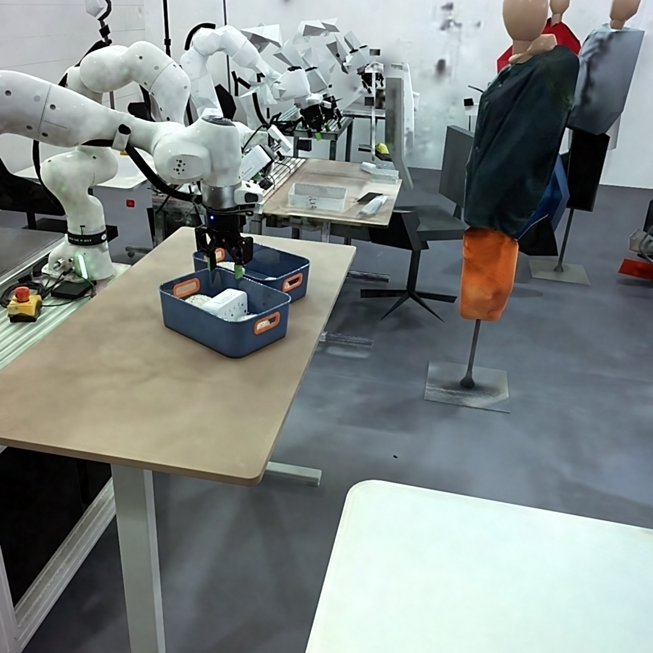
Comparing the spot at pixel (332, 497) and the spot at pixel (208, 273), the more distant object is the spot at pixel (332, 497).
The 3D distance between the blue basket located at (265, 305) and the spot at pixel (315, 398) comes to 1.4 meters.
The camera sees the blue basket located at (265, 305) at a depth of 1.6 meters.
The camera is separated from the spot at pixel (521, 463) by 2.6 meters.
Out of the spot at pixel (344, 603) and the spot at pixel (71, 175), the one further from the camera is the spot at pixel (71, 175).
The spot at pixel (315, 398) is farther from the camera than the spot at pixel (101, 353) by 1.5 meters.
